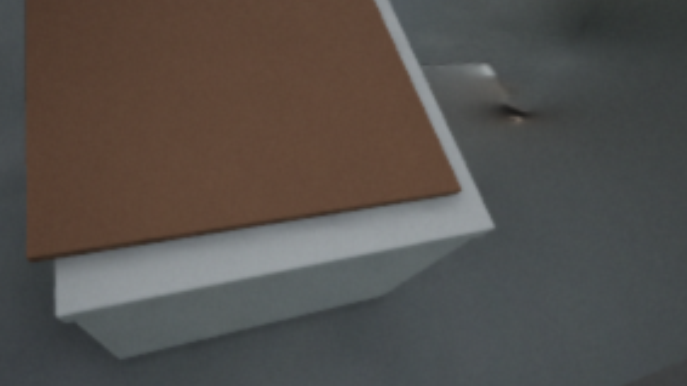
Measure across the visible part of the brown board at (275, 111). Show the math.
True size ~ 59.3 cm
Opposite edges: (26, 115), (424, 109)
Size in pixels = sqrt((424 - 26)**2 + (115 - 109)**2) = 398 px
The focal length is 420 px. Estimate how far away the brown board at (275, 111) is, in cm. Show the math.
Distance = focal length * true size / size in pixels = 420 * 59.3 / 398 = 62.6 cm
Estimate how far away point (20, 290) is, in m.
0.86
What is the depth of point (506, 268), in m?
1.20
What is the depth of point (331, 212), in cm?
59.5
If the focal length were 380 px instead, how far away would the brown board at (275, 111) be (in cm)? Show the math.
Distance = focal length * true size / size in pixels = 380 * 59.3 / 398 = 56.6 cm
